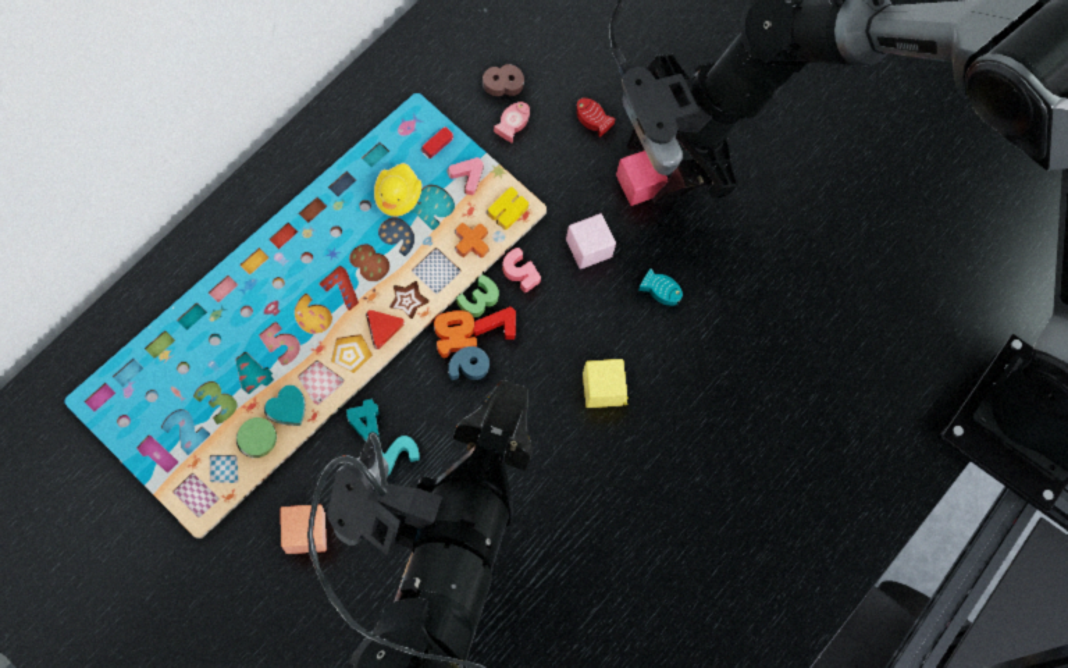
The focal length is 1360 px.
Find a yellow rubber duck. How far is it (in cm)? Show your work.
Pixel: (394, 198)
Edges: (397, 164), (397, 215)
Span in the image = 215 - 164 = 51 px
True span ~ 4.9 cm
Depth = focal length * true span / span in the image = 1360 * 4.9 / 51 = 130.7 cm
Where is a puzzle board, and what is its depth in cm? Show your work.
Pixel: (235, 359)
Edges: (130, 471), (477, 144)
Span in the image = sqrt((477 - 130)**2 + (471 - 144)**2) = 477 px
True span ~ 44.2 cm
Depth = focal length * true span / span in the image = 1360 * 44.2 / 477 = 126.0 cm
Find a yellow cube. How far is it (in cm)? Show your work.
Pixel: (598, 390)
Edges: (603, 360), (606, 406)
Span in the image = sqrt((606 - 603)**2 + (406 - 360)**2) = 46 px
True span ~ 4.3 cm
Depth = focal length * true span / span in the image = 1360 * 4.3 / 46 = 127.1 cm
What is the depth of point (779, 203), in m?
1.322
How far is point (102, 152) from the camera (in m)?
1.128
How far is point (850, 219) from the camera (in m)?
1.321
